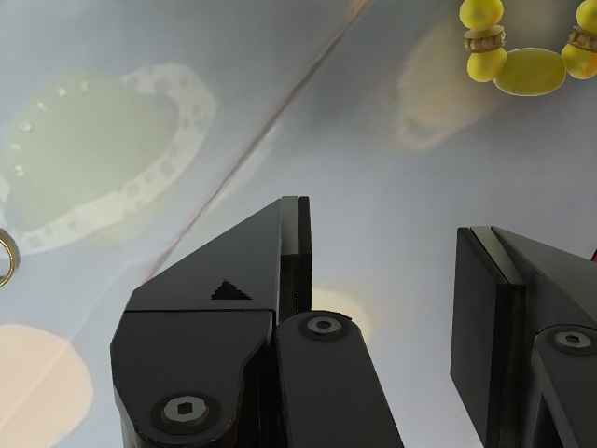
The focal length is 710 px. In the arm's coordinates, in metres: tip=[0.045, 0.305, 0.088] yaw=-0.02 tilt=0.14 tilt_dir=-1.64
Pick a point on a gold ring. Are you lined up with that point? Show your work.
Gold ring: at (10, 272)
Going straight down, the gripper lands at: (354, 138)
Gap right in the image ≈ -0.088 m
Gap up in the image ≈ -0.037 m
Image right, in the arm's axes = (cos(yaw), sin(yaw)) = (cos(-0.02), sin(-0.02)) = (1.000, -0.020)
Image up, in the arm's axes = (-sin(yaw), cos(yaw)) = (0.020, 1.000)
Move = gap right · image right + gap up · image up = -0.088 · (1.000, -0.020) + (-0.037) · (0.020, 1.000) = (-0.089, -0.035) m
Target = tip + move = (0.045, 0.305) + (-0.089, -0.035) = (-0.044, 0.270) m
Distance to move = √((-0.089)² + (-0.035)²) = 0.096 m
Lined up (within 0.02 m)? 0.096 ≥ 0.02, so no
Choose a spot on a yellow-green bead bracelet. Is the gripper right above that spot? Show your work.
Yellow-green bead bracelet: at (533, 65)
Going straight down, the gripper lands at: (354, 138)
Gap right in the image ≈ 0.037 m
Gap up in the image ≈ 0.021 m
Image right, in the arm's axes = (cos(yaw), sin(yaw)) = (cos(-0.02), sin(-0.02)) = (1.000, -0.020)
Image up, in the arm's axes = (-sin(yaw), cos(yaw)) = (0.020, 1.000)
Move = gap right · image right + gap up · image up = 0.037 · (1.000, -0.020) + 0.021 · (0.020, 1.000) = (0.037, 0.020) m
Target = tip + move = (0.045, 0.305) + (0.037, 0.020) = (0.082, 0.325) m
Distance to move = √(0.037² + 0.020²) = 0.042 m
Lined up (within 0.02 m)? 0.042 ≥ 0.02, so no
